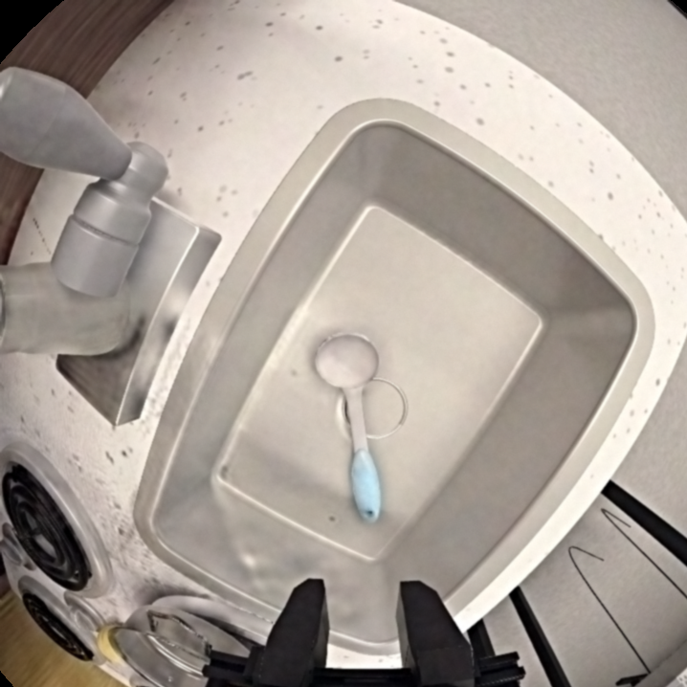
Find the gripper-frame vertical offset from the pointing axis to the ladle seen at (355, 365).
Viewed through the wrist-mounted camera, the ladle seen at (355, 365) is displaced vertically from the gripper's boresight by 78 mm up.
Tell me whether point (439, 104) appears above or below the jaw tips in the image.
In the image, point (439, 104) is above the jaw tips.
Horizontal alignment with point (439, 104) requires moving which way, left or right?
To line up with point (439, 104), the gripper must shift right.
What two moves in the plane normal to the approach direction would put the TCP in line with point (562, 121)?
To face point (562, 121) head-on, the hand should translate 96 mm to the right and 208 mm up.
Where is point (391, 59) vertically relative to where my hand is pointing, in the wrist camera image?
Viewed through the wrist-mounted camera, point (391, 59) is displaced vertically from the gripper's boresight by 230 mm up.
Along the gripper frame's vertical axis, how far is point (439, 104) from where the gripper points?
The gripper's vertical error to point (439, 104), expressed in its own frame, is 203 mm up.
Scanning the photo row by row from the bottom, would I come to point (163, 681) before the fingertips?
Yes.
